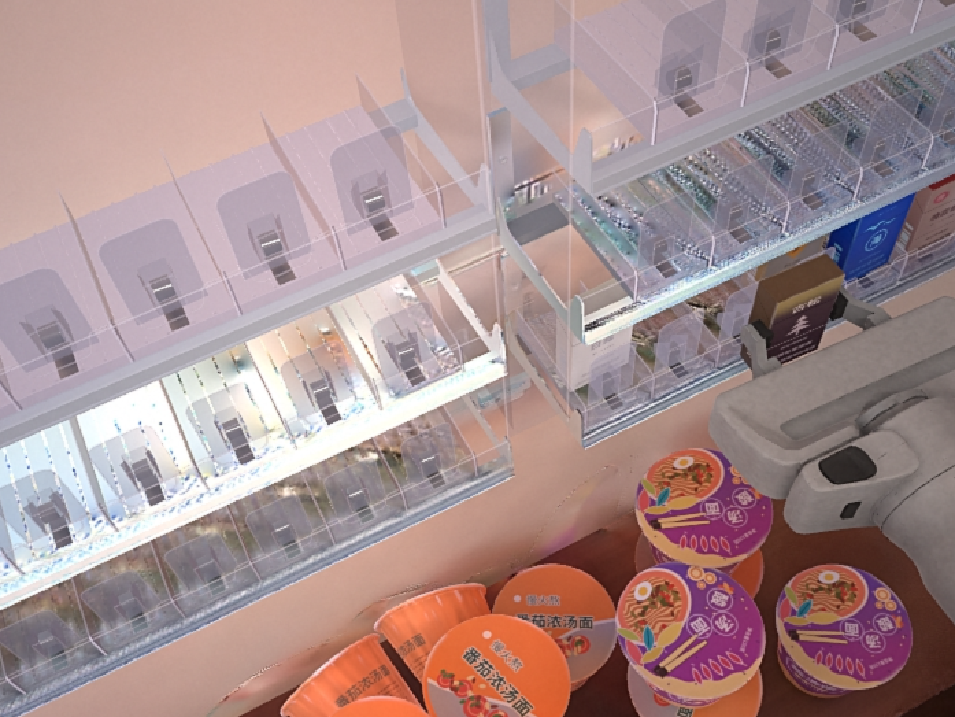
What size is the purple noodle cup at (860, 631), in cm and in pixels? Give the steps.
Real size ≈ 13.6 cm
Opposite edges: (777, 631), (912, 631)
Apparent size = 912 − 777 = 135 px
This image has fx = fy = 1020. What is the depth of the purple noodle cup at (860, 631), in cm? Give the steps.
Depth = focal length × real size ÷ apparent size = 1020 × 13.6 ÷ 135 = 102.8 cm
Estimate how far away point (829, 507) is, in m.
0.65
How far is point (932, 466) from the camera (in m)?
0.62
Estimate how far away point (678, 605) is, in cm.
98.5
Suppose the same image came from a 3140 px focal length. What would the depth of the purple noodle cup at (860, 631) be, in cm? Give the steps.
Depth = focal length × real size ÷ apparent size = 3140 × 13.6 ÷ 135 = 316.3 cm
